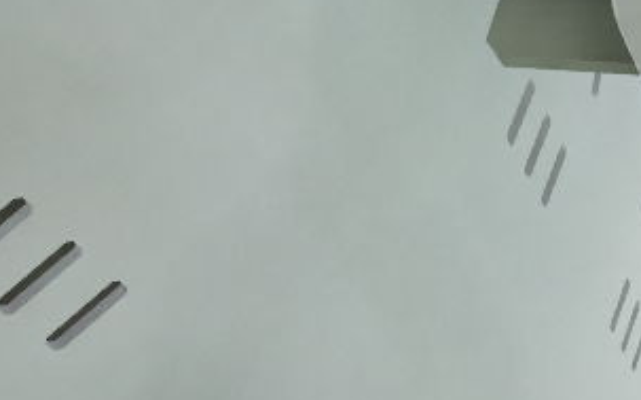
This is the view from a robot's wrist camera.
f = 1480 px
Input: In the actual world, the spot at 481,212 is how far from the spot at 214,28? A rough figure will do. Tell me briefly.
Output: Estimated: 5 cm.
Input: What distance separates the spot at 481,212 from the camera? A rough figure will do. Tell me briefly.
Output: I'd say 14 cm.
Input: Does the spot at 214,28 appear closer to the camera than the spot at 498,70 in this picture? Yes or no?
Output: Yes.
